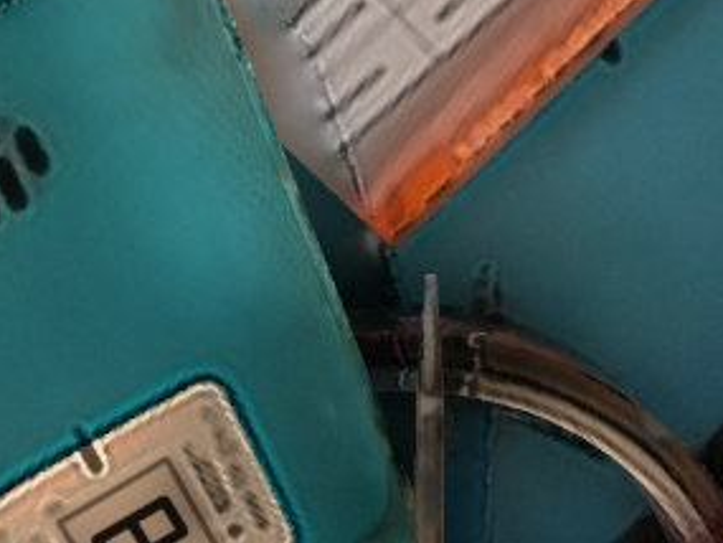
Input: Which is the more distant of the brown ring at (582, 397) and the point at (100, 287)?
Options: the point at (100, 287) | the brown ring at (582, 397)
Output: the brown ring at (582, 397)
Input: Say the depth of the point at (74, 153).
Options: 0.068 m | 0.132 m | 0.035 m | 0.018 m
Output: 0.132 m
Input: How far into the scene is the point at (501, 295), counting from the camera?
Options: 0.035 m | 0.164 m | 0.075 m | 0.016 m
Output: 0.164 m
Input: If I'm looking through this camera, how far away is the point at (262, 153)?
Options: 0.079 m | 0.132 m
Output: 0.132 m
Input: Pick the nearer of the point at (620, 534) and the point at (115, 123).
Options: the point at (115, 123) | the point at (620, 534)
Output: the point at (115, 123)
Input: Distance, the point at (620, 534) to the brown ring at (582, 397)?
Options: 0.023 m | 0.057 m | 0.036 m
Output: 0.023 m
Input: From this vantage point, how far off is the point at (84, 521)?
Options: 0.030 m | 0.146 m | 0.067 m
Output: 0.146 m
